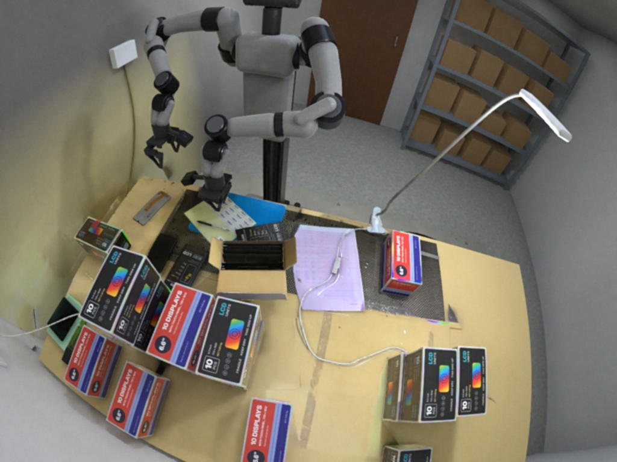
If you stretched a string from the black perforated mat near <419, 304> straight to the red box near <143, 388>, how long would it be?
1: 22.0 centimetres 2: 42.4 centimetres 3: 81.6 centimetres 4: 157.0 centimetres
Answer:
3
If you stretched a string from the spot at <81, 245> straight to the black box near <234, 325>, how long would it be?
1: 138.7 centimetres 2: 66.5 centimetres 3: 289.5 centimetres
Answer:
2
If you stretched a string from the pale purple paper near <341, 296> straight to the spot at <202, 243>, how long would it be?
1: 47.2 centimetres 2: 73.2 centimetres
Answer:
1
